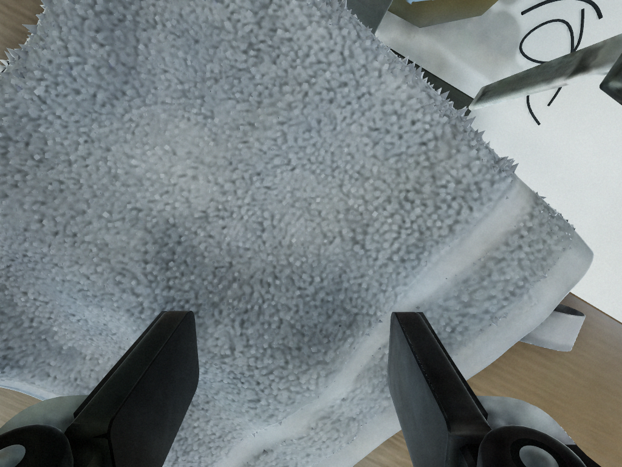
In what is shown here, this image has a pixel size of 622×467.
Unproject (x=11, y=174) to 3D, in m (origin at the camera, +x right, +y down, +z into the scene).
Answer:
(-0.084, -0.016, 0.097)

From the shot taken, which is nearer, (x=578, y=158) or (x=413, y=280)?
(x=413, y=280)

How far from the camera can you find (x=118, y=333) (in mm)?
119

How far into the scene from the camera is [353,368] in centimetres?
11.2

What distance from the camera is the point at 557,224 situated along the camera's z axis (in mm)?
108

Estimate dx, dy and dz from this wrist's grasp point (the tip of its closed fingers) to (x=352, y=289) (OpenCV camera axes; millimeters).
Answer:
(17, -9, 18)

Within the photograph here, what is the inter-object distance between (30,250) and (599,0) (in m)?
1.054

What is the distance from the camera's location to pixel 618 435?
15.2 cm

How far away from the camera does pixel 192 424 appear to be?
130 mm

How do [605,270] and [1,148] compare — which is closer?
[1,148]

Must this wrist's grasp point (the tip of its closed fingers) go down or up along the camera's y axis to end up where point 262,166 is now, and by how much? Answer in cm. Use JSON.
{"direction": "up", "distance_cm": 4.7}

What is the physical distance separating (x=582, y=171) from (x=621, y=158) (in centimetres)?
9.0

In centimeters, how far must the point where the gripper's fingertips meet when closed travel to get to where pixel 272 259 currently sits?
2.9

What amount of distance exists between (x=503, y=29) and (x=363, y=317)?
881 millimetres

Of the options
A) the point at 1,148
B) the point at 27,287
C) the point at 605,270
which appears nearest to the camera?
the point at 1,148

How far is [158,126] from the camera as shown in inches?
4.13

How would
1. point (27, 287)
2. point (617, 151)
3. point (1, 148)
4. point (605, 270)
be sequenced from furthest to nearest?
point (605, 270), point (617, 151), point (27, 287), point (1, 148)

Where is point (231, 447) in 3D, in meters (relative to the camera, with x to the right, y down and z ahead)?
(-0.031, 0.082, 0.132)

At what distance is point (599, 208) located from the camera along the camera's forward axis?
2.745 ft

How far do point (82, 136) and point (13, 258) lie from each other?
0.046 m

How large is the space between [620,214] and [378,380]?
3.384 ft

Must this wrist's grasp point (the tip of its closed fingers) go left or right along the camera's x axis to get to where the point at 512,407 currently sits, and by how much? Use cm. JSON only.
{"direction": "right", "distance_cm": 3.7}

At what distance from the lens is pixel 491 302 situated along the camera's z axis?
0.106 meters

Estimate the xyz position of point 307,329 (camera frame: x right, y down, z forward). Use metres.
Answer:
(-0.001, 0.030, 0.108)

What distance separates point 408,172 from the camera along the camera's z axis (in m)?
0.106

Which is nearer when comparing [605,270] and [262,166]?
[262,166]

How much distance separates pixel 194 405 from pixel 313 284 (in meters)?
0.068
